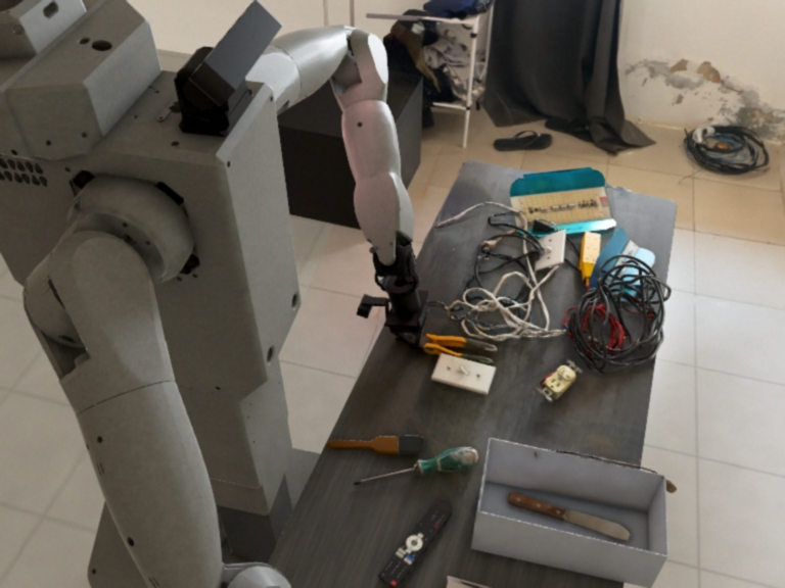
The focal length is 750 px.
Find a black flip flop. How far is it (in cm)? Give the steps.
Position in the image: (534, 140)
Endpoints: (492, 143), (552, 139)
Size in pixels = √((552 - 492)² + (143 - 139)²) = 60 px
True size ≈ 27.2 cm
Depth = focal length × true size / size in pixels = 750 × 27.2 / 60 = 340.0 cm
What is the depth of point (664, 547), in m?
1.146
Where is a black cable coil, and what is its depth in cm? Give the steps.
Position in the image: (594, 292)
Endpoints: (583, 296), (662, 341)
Size in pixels = √((662 - 583)² + (341 - 296)²) = 91 px
True size ≈ 18.5 cm
Depth = focal length × true size / size in pixels = 750 × 18.5 / 91 = 152.5 cm
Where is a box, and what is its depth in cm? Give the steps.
Position in the image: (574, 476)
Endpoints: (479, 491), (667, 531)
Size in pixels = √((667 - 479)² + (531 - 491)²) = 192 px
True size ≈ 31.2 cm
Depth = focal length × true size / size in pixels = 750 × 31.2 / 192 = 121.9 cm
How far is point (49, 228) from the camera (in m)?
1.018
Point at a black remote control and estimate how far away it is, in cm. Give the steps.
Position in the image: (406, 559)
Endpoints: (386, 583), (448, 501)
Size in pixels = √((448 - 386)² + (583 - 501)²) = 103 px
True size ≈ 17.7 cm
Depth = focal length × true size / size in pixels = 750 × 17.7 / 103 = 128.9 cm
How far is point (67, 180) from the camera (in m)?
0.944
